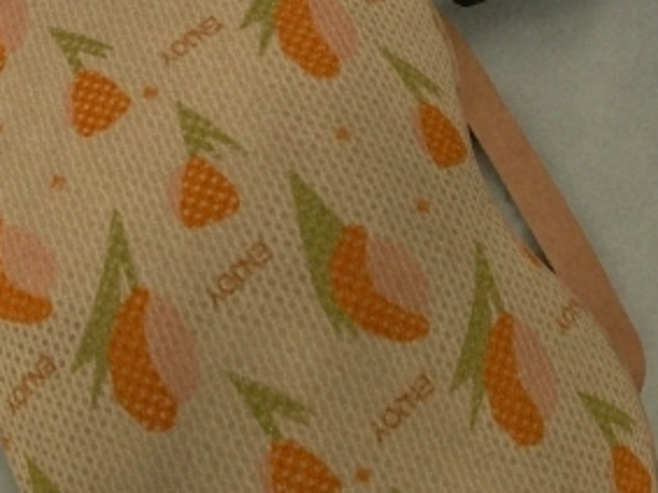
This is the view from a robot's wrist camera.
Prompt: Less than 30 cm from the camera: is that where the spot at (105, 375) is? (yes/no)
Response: Yes

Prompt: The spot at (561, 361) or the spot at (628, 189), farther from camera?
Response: spot at (628, 189)

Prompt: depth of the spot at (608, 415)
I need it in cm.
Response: 18.8

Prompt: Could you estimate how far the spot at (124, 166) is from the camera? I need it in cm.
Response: 18.3

